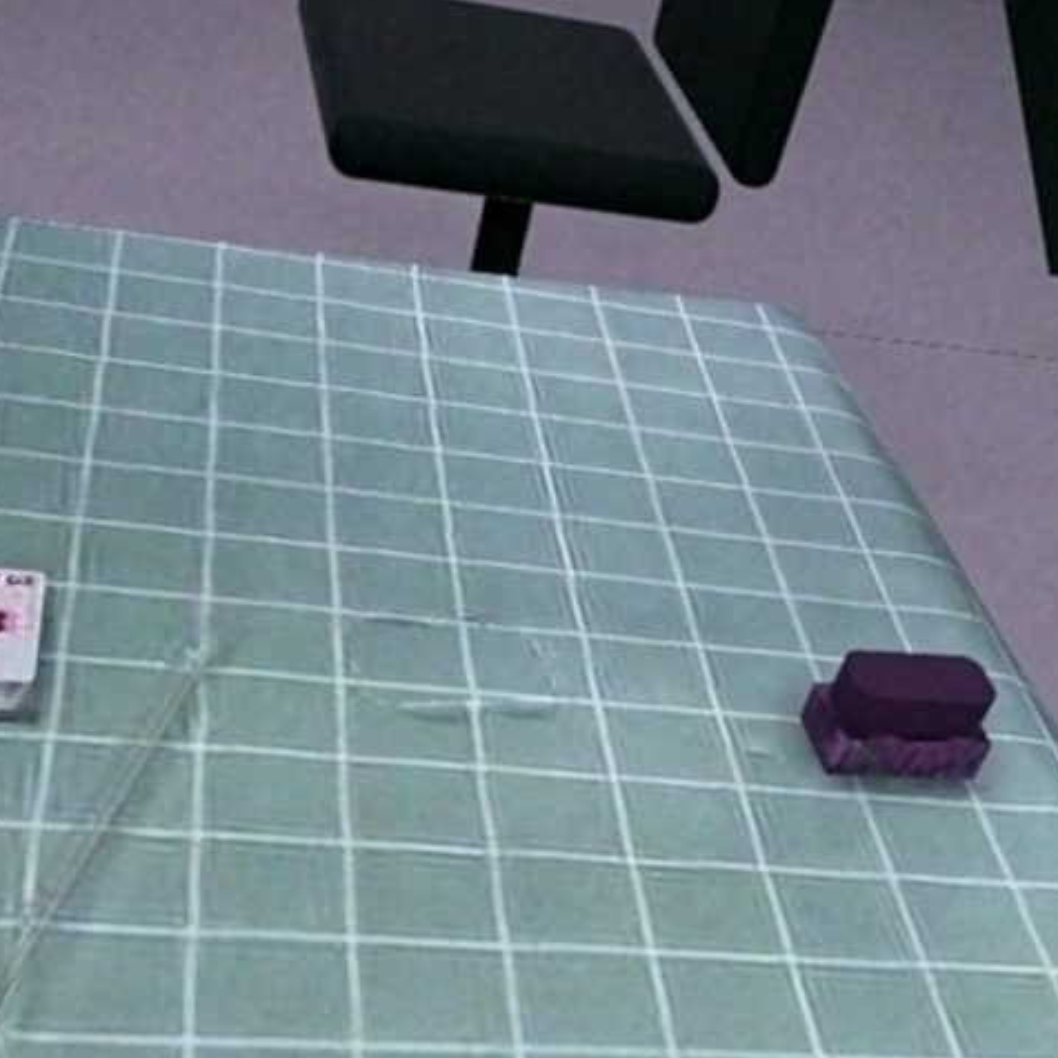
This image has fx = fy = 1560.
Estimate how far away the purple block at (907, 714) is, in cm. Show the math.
True size ≈ 6.6 cm
Opposite edges: (802, 710), (984, 717)
Size in pixels = √((984 - 802)² + (717 - 710)²) = 182 px
Depth = focal length · true size / size in pixels = 1560 · 6.6 / 182 = 56.6 cm
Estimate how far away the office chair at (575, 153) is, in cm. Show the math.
True size ≈ 39.9 cm
Opposite edges: (318, 109), (717, 178)
Size in pixels = √((717 - 318)² + (178 - 109)²) = 405 px
Depth = focal length · true size / size in pixels = 1560 · 39.9 / 405 = 153.7 cm
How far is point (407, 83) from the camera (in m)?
1.556
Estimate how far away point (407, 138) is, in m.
1.481
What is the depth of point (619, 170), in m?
1.543
